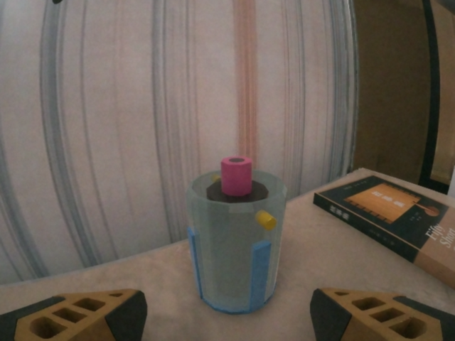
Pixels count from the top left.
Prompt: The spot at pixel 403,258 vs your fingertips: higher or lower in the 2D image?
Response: Higher.

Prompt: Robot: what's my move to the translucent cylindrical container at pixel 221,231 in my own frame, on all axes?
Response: 0.002 meters left, 0.031 meters up and 0.014 meters forward.

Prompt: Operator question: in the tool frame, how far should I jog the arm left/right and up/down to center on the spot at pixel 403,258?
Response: 0.152 meters right and 0.025 meters down.

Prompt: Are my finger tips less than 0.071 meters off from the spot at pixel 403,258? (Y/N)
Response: N.

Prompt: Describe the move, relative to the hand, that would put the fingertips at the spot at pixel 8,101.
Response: 0.205 meters left, 0.116 meters up and 0.057 meters forward.

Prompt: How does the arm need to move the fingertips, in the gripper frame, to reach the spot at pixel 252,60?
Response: 0.032 meters right, 0.171 meters up and 0.206 meters forward.

